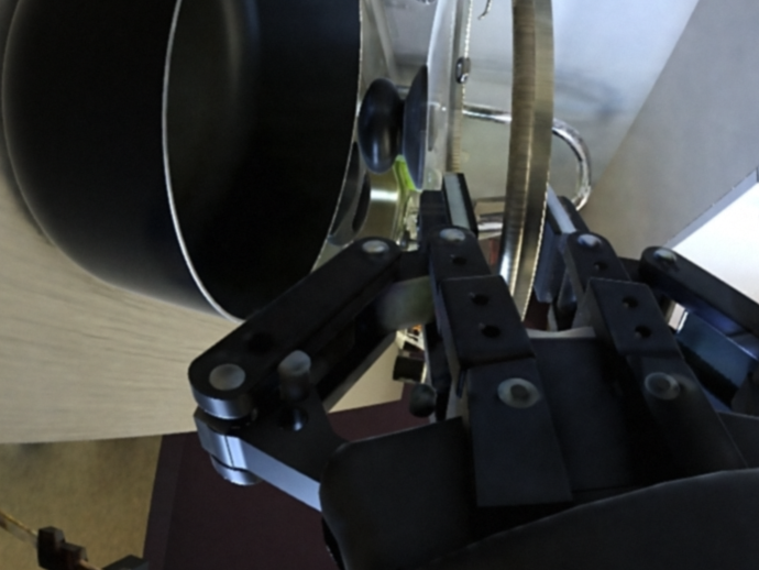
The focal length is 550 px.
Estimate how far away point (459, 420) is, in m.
0.082
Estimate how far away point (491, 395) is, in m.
0.079
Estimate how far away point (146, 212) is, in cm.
18.4
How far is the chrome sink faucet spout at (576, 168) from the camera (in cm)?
91.9
